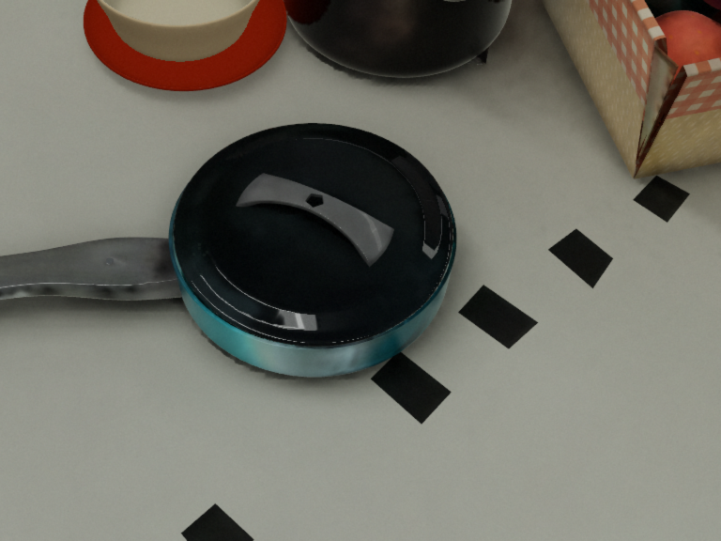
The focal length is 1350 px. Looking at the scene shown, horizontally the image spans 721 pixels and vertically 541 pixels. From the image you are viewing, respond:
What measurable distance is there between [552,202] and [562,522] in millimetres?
155

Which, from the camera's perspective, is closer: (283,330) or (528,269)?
(283,330)

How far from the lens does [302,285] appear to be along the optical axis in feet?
1.678

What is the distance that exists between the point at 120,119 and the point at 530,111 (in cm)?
18.8

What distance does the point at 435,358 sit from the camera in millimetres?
536

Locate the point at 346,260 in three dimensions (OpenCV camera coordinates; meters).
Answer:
(-0.005, -0.004, 0.518)

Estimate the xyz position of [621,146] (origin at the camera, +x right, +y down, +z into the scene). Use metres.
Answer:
(0.116, -0.055, 0.599)

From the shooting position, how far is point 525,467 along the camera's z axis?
50.7 cm

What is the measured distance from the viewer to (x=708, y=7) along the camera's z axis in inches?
24.07

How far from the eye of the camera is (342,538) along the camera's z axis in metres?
0.487

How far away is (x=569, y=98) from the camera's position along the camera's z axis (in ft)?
2.058

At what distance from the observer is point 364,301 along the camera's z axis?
1.668 ft

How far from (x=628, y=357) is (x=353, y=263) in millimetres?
118

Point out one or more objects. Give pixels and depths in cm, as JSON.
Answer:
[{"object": "teal frying pan", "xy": [69, 265], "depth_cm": 52.6}, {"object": "frying pan lid", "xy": [244, 243], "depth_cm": 52.3}]

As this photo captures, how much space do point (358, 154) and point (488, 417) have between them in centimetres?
12.0

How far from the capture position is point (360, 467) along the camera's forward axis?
505mm

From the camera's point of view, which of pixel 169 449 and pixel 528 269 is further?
pixel 528 269

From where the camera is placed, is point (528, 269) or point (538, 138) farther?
point (538, 138)
